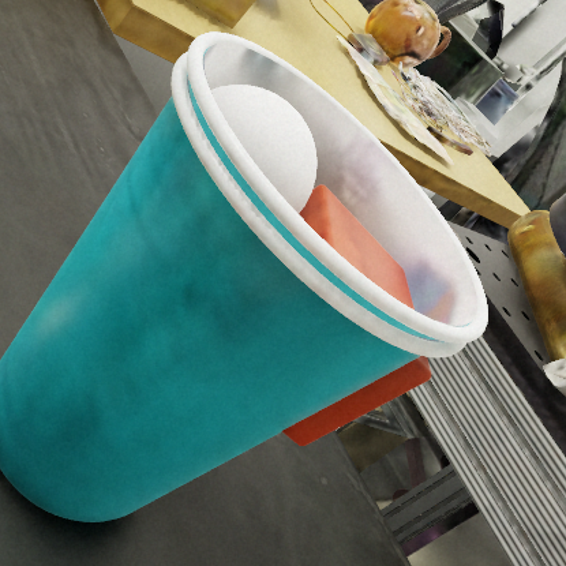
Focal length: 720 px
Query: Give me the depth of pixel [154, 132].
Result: 161 mm.
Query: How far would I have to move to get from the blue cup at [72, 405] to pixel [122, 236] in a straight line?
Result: roughly 46 mm
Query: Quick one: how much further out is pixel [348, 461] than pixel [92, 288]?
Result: Roughly 165 mm farther from the camera.
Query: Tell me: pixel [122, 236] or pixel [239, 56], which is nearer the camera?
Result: Should be pixel [122, 236].
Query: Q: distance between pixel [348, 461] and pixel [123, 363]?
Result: Close to 191 mm.
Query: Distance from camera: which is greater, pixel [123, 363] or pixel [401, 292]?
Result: Pixel [401, 292] is deeper.
